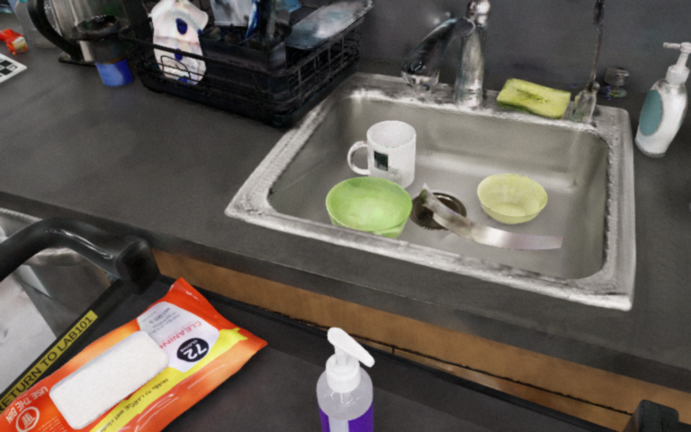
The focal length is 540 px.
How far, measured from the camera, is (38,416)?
54.8cm

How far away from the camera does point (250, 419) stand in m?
0.580

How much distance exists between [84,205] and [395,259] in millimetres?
476

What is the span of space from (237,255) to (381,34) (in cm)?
61.5

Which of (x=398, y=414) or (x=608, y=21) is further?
(x=608, y=21)

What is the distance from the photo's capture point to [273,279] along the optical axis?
0.728 m

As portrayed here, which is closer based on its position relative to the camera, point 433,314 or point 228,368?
point 228,368

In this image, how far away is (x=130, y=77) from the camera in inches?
43.20

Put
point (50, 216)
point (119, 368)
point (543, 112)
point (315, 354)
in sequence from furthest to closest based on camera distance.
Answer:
point (543, 112) > point (50, 216) > point (315, 354) > point (119, 368)

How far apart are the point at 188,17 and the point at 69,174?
13.33 inches

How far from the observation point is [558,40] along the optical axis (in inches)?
39.06

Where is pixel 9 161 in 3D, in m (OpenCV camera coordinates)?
(-0.566, -0.092, 0.904)

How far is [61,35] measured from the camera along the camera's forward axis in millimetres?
1130

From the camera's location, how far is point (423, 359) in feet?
2.496

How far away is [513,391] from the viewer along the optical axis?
2.406 ft

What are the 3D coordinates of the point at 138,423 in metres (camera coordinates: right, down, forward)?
(-0.208, 0.208, 0.537)

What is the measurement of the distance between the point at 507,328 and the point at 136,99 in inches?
32.20
